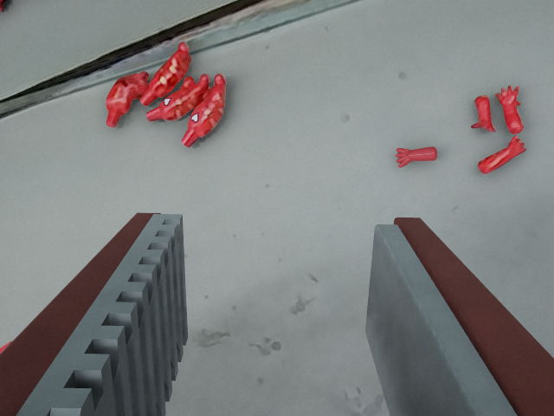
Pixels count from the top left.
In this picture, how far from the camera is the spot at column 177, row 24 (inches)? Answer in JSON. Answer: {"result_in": 11.0}
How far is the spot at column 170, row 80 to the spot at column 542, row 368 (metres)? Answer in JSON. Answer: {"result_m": 0.280}
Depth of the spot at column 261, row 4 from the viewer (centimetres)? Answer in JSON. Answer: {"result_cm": 28.7}
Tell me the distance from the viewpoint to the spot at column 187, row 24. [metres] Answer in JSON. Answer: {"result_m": 0.291}
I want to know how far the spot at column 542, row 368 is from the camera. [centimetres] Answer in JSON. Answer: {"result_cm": 3.9}
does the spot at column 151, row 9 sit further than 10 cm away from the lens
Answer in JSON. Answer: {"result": true}
